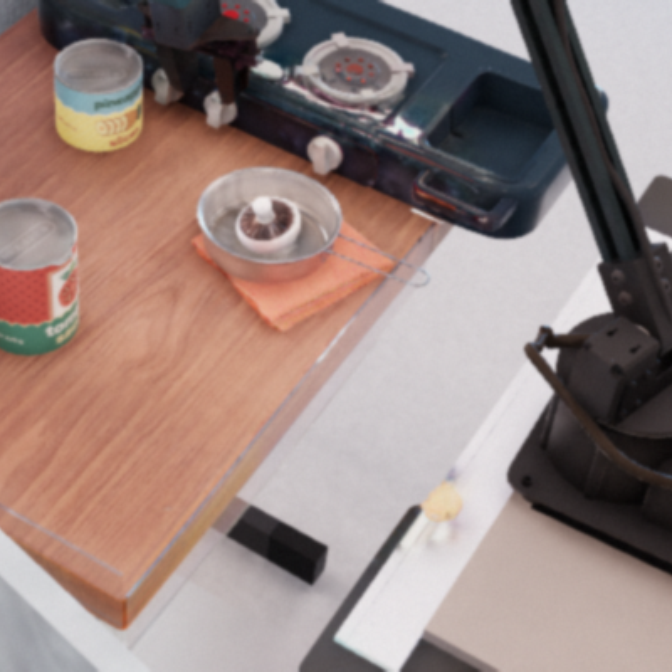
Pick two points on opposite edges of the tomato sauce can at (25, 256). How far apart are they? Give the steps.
Actual span ≈ 10.3 cm
Edge pixels: (23, 198), (29, 356)
Apparent span = √((29 - 23)² + (356 - 198)²) = 158 px
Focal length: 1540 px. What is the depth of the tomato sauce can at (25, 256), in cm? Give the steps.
Depth = focal length · actual span / apparent span = 1540 · 10.3 / 158 = 100.4 cm
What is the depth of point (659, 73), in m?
2.446
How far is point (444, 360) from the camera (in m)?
2.004
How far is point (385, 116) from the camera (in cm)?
113.5
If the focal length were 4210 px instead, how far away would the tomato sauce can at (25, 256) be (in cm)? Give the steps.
Depth = focal length · actual span / apparent span = 4210 · 10.3 / 158 = 274.4 cm
